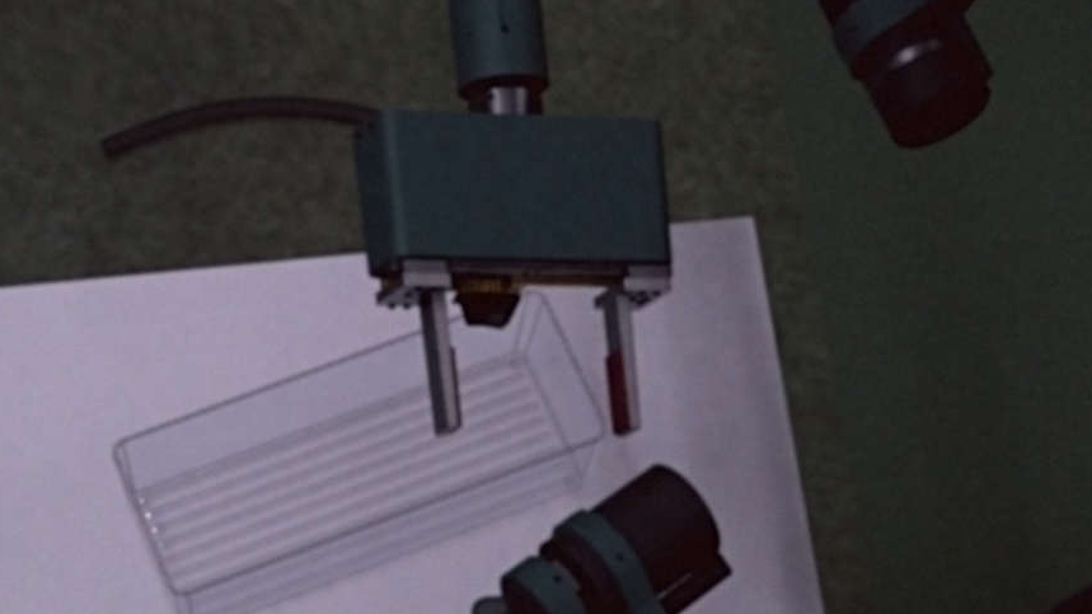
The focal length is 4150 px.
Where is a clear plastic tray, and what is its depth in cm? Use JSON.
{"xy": [228, 493], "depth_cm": 231.9}
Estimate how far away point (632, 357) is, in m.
2.04
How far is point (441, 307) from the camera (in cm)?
200.5
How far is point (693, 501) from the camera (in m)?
1.98
